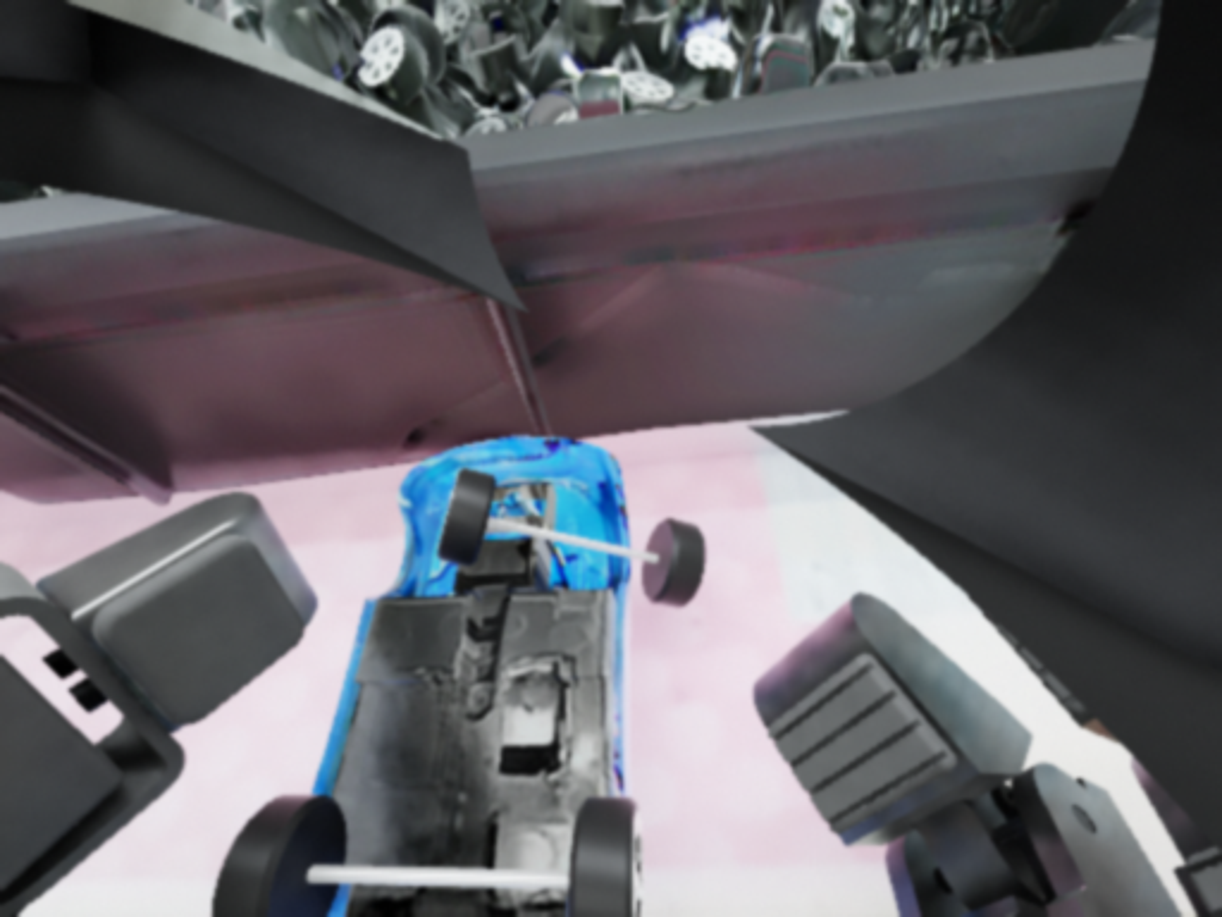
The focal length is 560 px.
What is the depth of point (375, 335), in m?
0.135
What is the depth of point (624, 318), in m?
0.135
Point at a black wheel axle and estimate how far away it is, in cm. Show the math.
Position in the image: (686, 552)
Edges: (446, 512), (703, 575)
Span in pixels = √((703 - 446)² + (575 - 512)²) = 265 px
Actual span ≈ 5.6 cm
Distance = focal length · actual span / span in pixels = 560 · 5.6 / 265 = 11.8 cm
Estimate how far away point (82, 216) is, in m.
0.102
